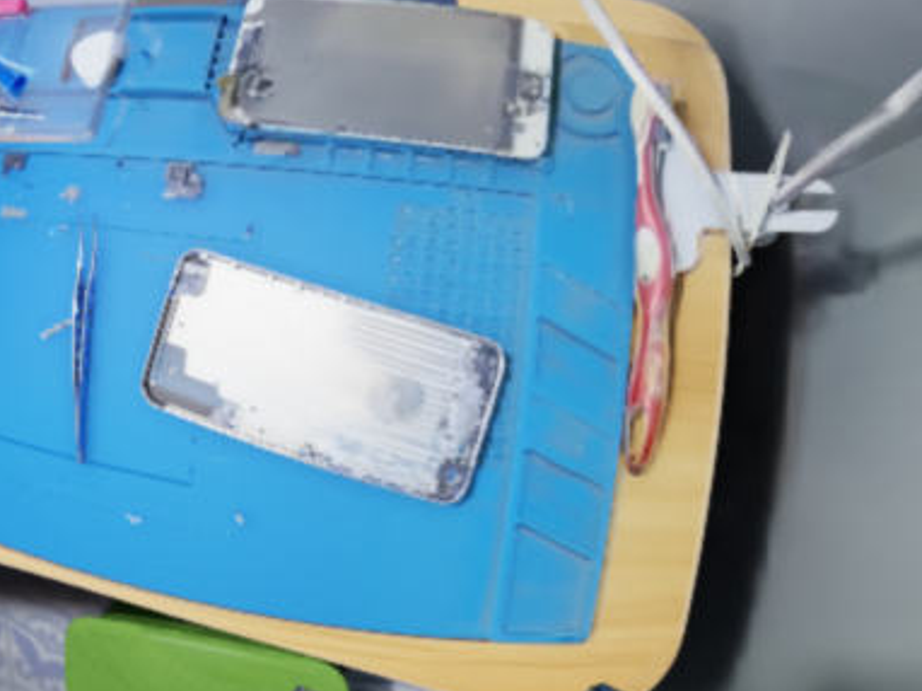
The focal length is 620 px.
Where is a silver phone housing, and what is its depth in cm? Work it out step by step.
Pixel: (370, 416)
Opposite edges: (157, 326), (487, 429)
Apparent size = √((487 - 157)² + (429 - 326)²) = 346 px
Physical size ≈ 15.9 cm
Distance = focal length × physical size / apparent size = 620 × 15.9 / 346 = 28.5 cm
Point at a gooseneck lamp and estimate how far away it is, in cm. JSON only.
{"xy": [833, 155], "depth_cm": 20.1}
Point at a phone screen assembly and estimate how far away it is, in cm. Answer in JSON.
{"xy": [278, 80], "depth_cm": 27.6}
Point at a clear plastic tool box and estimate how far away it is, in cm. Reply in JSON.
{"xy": [85, 3], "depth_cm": 28.6}
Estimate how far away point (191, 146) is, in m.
0.286
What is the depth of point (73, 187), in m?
0.280
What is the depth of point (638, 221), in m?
0.269
